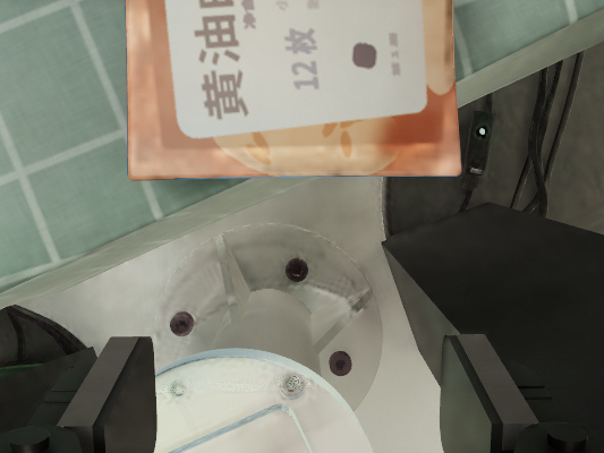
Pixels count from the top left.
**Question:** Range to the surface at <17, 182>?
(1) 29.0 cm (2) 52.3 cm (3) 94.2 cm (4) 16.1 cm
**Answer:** (1)

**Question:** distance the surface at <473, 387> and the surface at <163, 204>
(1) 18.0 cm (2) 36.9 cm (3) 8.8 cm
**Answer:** (1)

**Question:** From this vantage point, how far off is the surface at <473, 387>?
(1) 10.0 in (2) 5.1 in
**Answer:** (2)

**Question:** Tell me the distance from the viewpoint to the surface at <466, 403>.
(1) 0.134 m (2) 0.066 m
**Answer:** (1)

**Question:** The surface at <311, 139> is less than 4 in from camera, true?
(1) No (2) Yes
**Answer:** (1)

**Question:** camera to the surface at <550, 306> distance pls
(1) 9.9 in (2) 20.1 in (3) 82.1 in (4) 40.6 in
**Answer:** (2)

